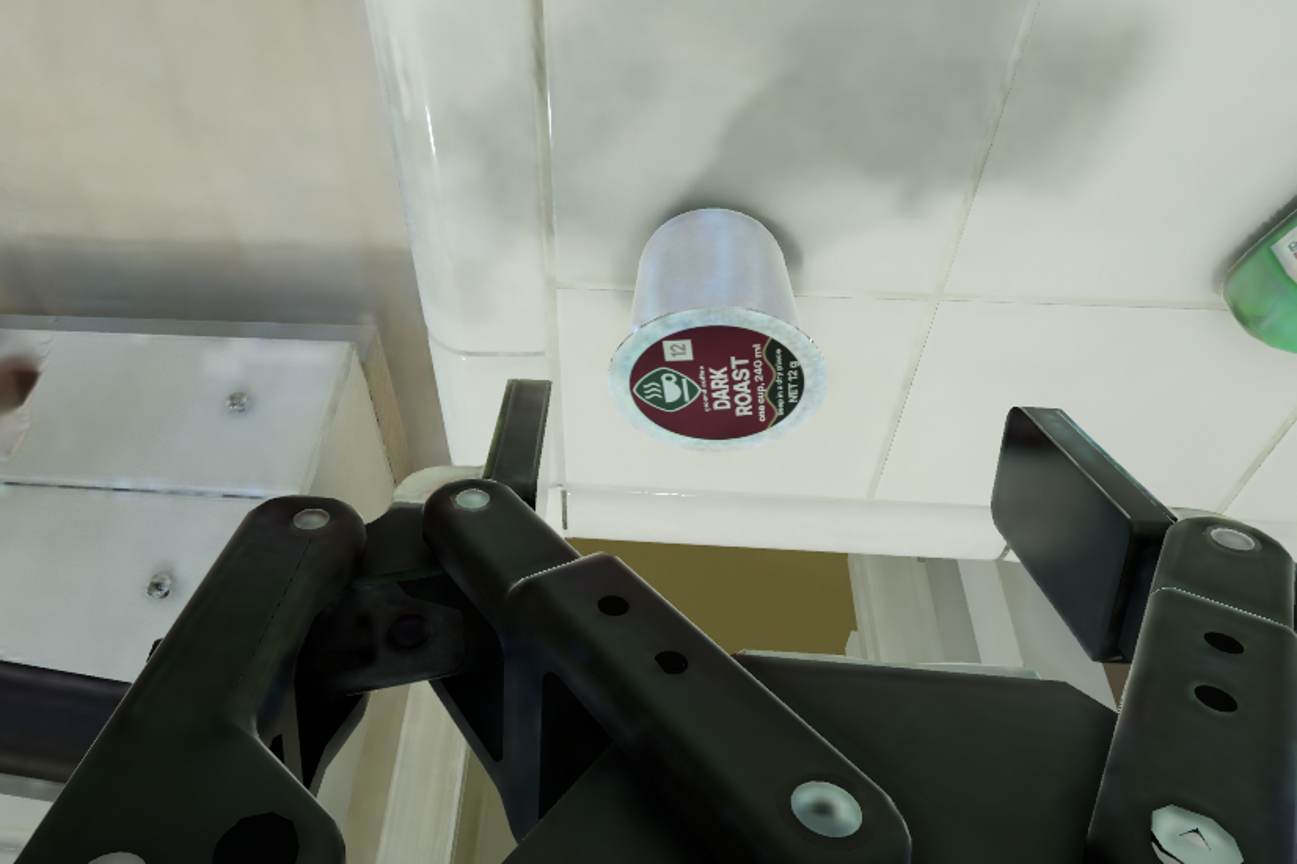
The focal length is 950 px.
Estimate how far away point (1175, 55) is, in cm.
20.4
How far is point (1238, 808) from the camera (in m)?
0.07
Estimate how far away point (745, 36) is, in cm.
21.1
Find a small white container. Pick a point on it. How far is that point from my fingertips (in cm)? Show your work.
Where the fingertips would meet: at (763, 421), depth ≈ 16.8 cm
Small white container: at (701, 296), depth ≈ 21.4 cm
Forward = object depth − fingertip depth = 21.4 − 16.8 = 4.6 cm
Right of the fingertips ≈ -0.3 cm
Down from the fingertips ≈ -2.3 cm
Straight-line distance = √(forward² + right² + down²) = √(4.6² + (-0.3)² + (-2.3)²) = 5.2 cm
